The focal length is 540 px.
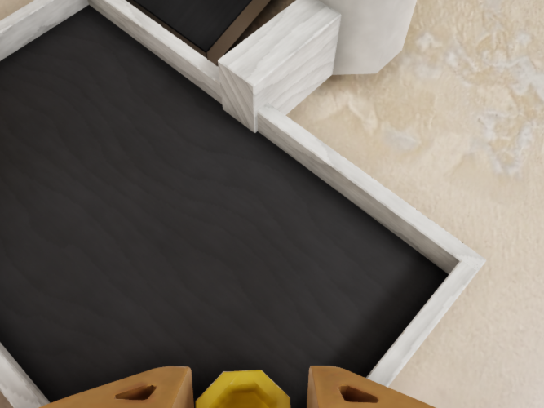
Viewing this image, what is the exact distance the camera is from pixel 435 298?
0.359 ft

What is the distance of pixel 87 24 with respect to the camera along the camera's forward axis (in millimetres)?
157

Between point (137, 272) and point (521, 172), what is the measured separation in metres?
0.118

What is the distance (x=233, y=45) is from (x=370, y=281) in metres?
0.089

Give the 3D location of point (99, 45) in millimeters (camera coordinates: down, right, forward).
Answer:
(-46, -49, 153)

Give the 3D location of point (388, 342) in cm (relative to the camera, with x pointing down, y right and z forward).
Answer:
(2.9, 2.4, 11.3)

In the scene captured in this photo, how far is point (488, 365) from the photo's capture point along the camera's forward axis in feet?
0.502

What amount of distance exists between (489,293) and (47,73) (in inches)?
5.50

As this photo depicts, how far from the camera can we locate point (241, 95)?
0.427 feet

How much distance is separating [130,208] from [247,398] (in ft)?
0.184

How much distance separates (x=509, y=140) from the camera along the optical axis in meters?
0.168

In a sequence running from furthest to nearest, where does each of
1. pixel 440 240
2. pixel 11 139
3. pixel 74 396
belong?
pixel 11 139 > pixel 440 240 > pixel 74 396

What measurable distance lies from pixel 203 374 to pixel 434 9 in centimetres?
13.6

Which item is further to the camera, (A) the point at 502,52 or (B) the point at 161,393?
(A) the point at 502,52

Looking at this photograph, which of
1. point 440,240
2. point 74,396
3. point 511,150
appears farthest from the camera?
point 511,150

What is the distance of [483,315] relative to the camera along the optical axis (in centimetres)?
15.6

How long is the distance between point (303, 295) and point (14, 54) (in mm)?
107

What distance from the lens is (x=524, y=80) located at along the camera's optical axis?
17.3 centimetres

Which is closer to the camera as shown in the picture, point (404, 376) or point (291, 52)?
point (291, 52)

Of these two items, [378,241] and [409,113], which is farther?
[409,113]

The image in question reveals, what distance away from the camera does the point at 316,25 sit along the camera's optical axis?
13.3cm

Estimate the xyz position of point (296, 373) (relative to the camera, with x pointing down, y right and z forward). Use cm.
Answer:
(3.4, 0.5, 11.0)

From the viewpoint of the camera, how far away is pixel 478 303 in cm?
15.7
